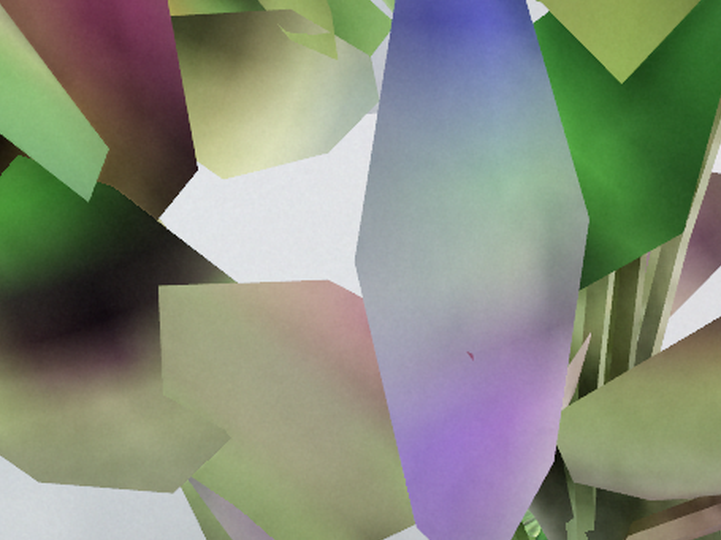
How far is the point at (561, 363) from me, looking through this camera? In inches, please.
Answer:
Depth: 2.5 in.
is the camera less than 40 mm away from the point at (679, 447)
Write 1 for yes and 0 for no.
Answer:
0
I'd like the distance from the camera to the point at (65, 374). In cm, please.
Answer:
It's 7.7 cm away.
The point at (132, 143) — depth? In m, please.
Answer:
The depth is 0.078 m.
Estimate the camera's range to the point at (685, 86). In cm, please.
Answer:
6.3 cm or so.
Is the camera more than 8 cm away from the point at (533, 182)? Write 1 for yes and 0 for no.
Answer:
0
